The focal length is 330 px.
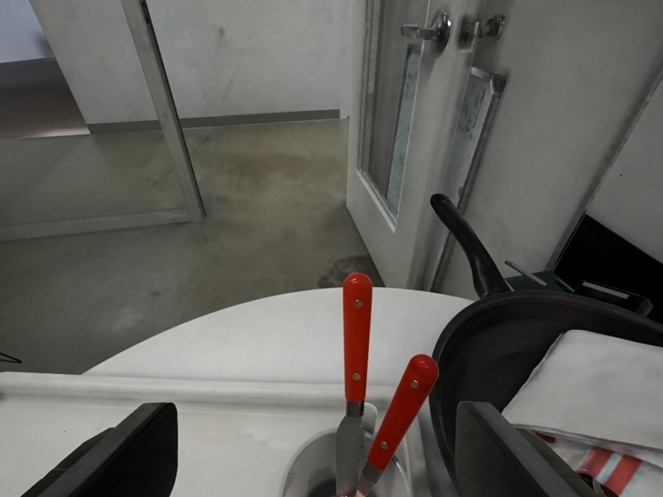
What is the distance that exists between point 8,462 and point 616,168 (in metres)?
0.891

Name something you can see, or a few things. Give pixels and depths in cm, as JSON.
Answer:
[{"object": "red handled utensil", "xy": [425, 378], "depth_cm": 18.4}, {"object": "red-handled knife", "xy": [359, 313], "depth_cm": 19.2}]

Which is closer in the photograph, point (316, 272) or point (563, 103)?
point (563, 103)

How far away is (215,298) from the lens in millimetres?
1438

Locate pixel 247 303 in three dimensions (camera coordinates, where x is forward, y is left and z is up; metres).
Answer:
(0.453, 0.117, -0.076)

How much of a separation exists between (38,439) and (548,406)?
476mm

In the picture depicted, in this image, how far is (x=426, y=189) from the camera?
97.9 centimetres

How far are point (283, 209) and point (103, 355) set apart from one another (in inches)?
46.14

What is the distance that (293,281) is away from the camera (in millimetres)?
1522

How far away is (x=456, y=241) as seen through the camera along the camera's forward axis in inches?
43.81

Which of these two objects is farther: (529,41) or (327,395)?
(529,41)

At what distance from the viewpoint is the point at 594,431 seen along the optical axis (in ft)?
0.827

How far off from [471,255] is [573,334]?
0.451 ft

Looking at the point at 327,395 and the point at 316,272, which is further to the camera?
the point at 316,272

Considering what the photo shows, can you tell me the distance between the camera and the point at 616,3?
53.8 centimetres

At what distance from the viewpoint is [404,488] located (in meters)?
0.203

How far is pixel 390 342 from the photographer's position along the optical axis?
0.403m

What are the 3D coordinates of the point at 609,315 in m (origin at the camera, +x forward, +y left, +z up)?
(0.374, -0.318, -0.077)
